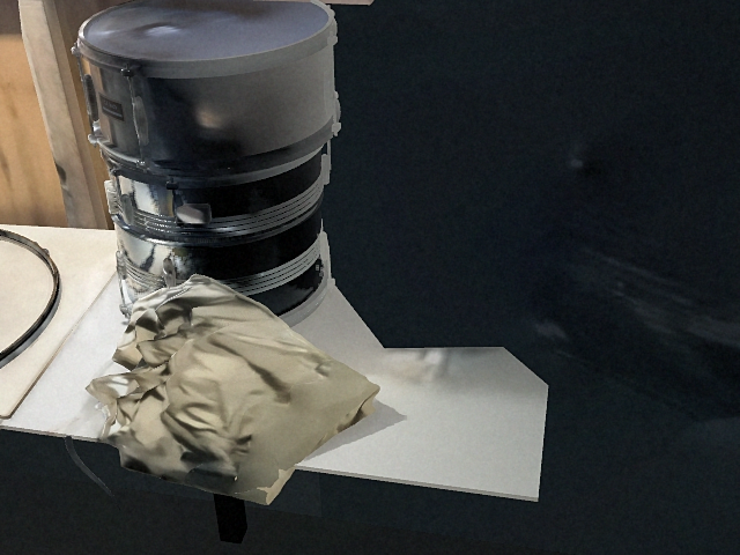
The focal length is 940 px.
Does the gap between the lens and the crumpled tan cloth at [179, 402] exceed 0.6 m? Yes
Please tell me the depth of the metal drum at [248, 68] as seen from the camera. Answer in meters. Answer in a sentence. The estimated depth of the metal drum at [248, 68] from the camera is 1.28 m.
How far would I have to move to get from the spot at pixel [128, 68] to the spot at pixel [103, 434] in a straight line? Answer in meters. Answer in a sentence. The 3D distance between the spot at pixel [128, 68] and the spot at pixel [103, 434] comes to 0.51 m.
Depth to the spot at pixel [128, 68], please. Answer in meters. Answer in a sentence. The z-distance from the camera to the spot at pixel [128, 68] is 1.28 m.
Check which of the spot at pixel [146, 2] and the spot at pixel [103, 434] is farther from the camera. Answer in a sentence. Of the two, the spot at pixel [146, 2] and the spot at pixel [103, 434], the farther is the spot at pixel [146, 2].
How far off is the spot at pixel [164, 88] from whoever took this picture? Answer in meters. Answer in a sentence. The z-distance from the camera to the spot at pixel [164, 88] is 1.29 m.
